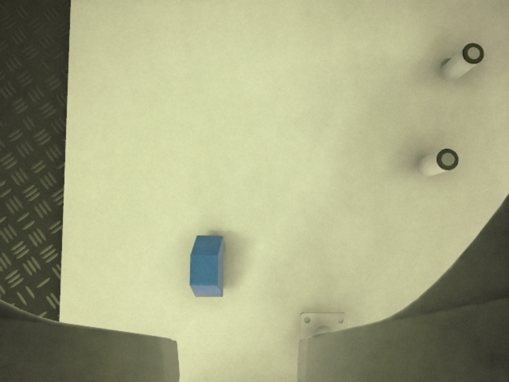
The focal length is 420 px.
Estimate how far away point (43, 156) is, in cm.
17.6
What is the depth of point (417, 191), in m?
0.166
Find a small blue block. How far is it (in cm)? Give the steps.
Position in the image: (206, 263)
Endpoints: (206, 235), (206, 296)
Apparent size = 296 - 235 = 61 px
Actual size ≈ 2.1 cm
Depth = focal length * actual size / apparent size = 420 * 2.1 / 61 = 14.5 cm
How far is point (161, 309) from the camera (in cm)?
16.2
